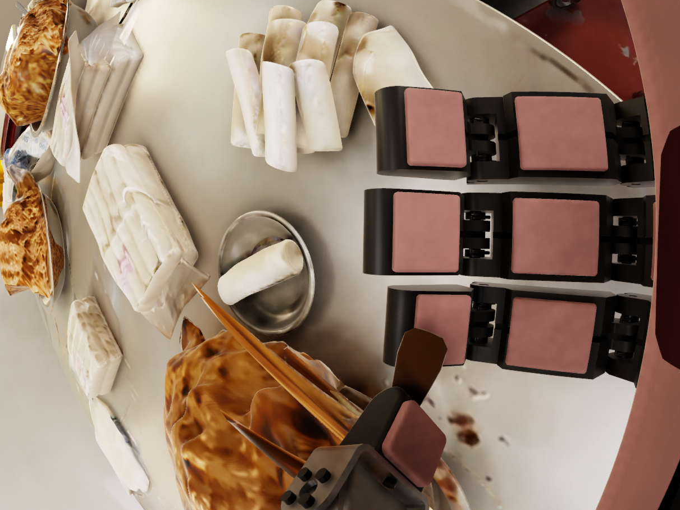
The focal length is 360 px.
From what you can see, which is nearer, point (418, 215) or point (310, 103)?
point (418, 215)

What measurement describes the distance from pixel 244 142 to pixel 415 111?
5.39 inches

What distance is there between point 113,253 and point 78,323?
0.213 m

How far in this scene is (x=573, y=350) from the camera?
3.86 inches

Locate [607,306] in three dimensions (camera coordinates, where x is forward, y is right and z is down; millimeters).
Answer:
(95, 88, 17)

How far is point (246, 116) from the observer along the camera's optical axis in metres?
0.183

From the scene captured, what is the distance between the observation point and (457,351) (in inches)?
4.42

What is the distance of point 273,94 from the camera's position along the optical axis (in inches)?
6.36

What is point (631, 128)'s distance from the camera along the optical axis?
87mm

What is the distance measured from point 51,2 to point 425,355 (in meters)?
0.585

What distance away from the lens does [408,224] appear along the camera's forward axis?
0.104 m

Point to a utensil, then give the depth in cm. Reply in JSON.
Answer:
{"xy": [426, 345], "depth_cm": 10.0}

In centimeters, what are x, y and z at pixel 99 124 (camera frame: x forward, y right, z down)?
(33.5, -27.8, -15.0)

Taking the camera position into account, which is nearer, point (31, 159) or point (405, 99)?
point (405, 99)

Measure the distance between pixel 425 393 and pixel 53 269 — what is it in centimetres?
62.5

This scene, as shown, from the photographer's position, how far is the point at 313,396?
5.18 inches

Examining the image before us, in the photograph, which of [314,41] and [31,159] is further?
[31,159]

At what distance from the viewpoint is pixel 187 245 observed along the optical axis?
0.928ft
